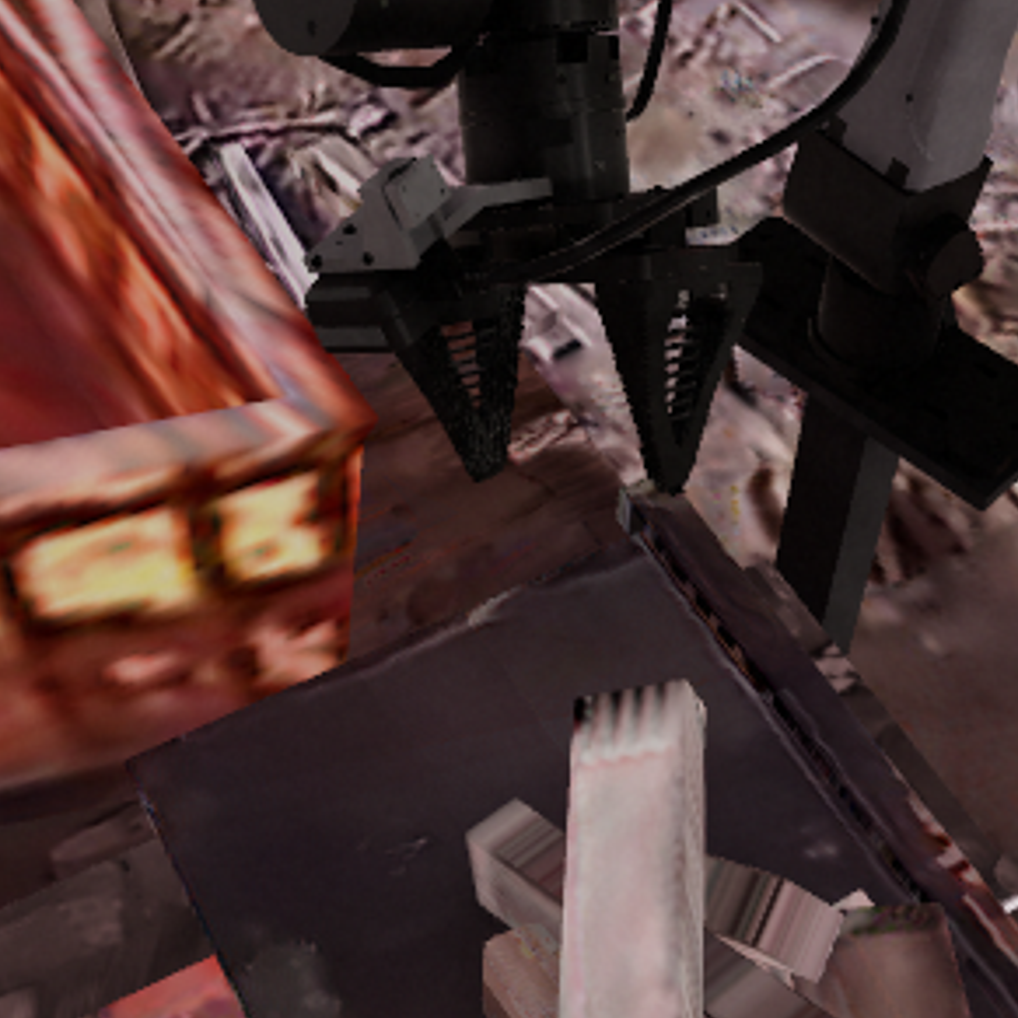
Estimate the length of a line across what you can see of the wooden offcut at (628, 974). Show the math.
Physical size ≈ 5.4 cm
Opposite edges: (560, 974), (703, 974)
Size in the image = 703 - 560 = 143 px
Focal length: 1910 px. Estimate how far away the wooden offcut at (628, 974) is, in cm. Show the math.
Depth = focal length × physical size / size in the image = 1910 × 5.4 / 143 = 72.1 cm
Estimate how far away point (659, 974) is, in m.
0.71
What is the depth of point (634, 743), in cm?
77.2
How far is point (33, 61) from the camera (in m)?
1.08
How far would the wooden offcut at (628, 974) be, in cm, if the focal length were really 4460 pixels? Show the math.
Depth = focal length × physical size / size in the image = 4460 × 5.4 / 143 = 168.4 cm
